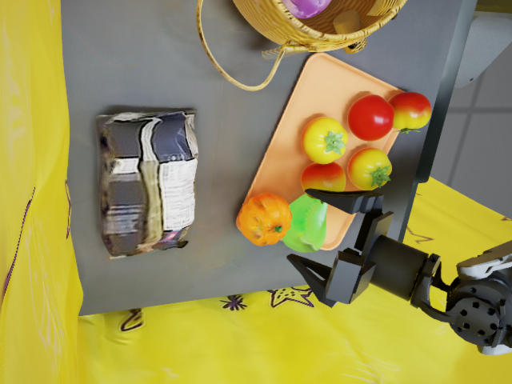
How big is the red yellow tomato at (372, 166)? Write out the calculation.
Actual size ~ 7.0 cm
Opposite edges: (349, 178), (388, 159)
Size in the image = sqrt((388 - 349)**2 + (178 - 159)**2) = 43 px
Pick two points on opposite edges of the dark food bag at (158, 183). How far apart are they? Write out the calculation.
Actual size ~ 12.8 cm
Opposite edges: (98, 187), (195, 182)
Size in the image = sqrt((195 - 98)**2 + (187 - 182)**2) = 97 px
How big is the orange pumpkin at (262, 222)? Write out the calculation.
Actual size ~ 8.3 cm
Opposite edges: (248, 239), (283, 199)
Size in the image = sqrt((283 - 248)**2 + (239 - 199)**2) = 53 px
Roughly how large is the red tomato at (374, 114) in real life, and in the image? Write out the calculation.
Actual size ~ 6.9 cm
Opposite edges: (354, 135), (387, 102)
Size in the image = sqrt((387 - 354)**2 + (135 - 102)**2) = 47 px
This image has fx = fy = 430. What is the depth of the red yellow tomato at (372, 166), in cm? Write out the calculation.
Depth = focal length * actual size / size in the image = 430 * 7.0 / 43 = 70.0 cm
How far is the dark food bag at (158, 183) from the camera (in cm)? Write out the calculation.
Depth = focal length * actual size / size in the image = 430 * 12.8 / 97 = 56.7 cm
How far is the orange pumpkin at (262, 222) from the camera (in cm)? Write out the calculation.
Depth = focal length * actual size / size in the image = 430 * 8.3 / 53 = 67.3 cm
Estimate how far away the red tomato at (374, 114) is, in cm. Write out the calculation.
Depth = focal length * actual size / size in the image = 430 * 6.9 / 47 = 63.1 cm
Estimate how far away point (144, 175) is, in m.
0.56
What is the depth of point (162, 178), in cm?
56.5
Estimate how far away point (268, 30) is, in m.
0.49
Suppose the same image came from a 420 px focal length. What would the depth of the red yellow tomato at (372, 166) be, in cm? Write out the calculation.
Depth = focal length * actual size / size in the image = 420 * 7.0 / 43 = 68.4 cm
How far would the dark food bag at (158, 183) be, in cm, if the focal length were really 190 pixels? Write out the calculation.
Depth = focal length * actual size / size in the image = 190 * 12.8 / 97 = 25.1 cm
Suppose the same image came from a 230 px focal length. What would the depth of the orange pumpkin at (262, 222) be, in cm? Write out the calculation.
Depth = focal length * actual size / size in the image = 230 * 8.3 / 53 = 36.0 cm
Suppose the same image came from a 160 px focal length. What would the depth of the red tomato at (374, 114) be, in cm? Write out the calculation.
Depth = focal length * actual size / size in the image = 160 * 6.9 / 47 = 23.5 cm
